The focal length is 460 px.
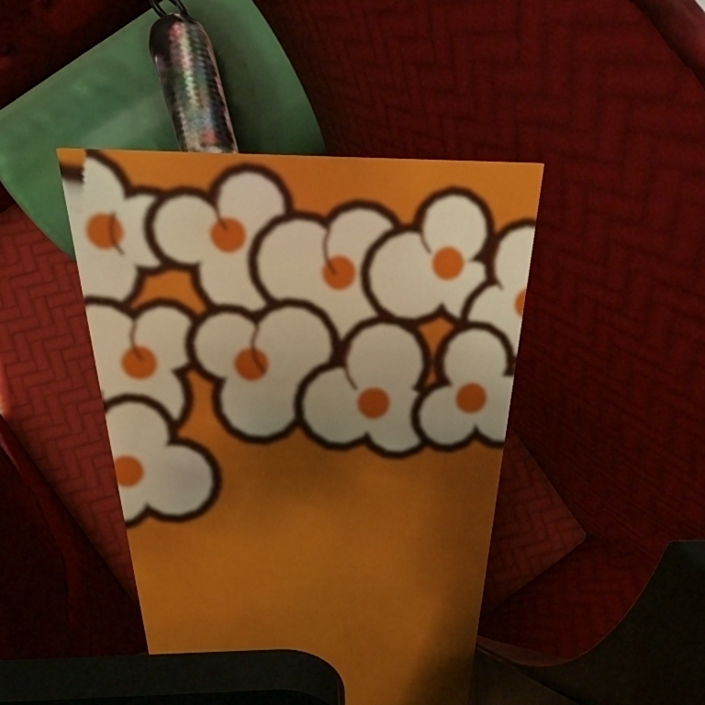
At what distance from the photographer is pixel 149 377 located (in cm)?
8.3

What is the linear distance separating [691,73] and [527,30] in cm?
3.8

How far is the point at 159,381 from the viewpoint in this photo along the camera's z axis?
83 mm

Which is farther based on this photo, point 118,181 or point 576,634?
point 576,634

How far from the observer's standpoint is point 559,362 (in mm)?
169

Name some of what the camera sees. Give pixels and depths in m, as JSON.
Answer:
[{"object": "shiny metallic cylinder", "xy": [210, 128], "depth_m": 0.139}, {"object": "orange floral container", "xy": [288, 364], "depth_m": 0.085}]

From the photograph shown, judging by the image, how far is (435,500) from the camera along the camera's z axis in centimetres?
9.2

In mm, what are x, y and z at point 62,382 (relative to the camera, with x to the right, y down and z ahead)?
(-146, 15, 232)

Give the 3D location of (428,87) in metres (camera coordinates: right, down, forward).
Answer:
(0.023, -0.081, 0.141)

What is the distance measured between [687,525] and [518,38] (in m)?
0.172

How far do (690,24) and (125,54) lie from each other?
167mm

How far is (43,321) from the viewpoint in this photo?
0.764 feet

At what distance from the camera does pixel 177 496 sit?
87 millimetres

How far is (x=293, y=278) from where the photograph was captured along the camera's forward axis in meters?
0.083

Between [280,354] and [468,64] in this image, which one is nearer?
[280,354]

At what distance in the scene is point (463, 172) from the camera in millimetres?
84

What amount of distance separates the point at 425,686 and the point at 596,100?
0.136 metres

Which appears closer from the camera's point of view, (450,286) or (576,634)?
(450,286)
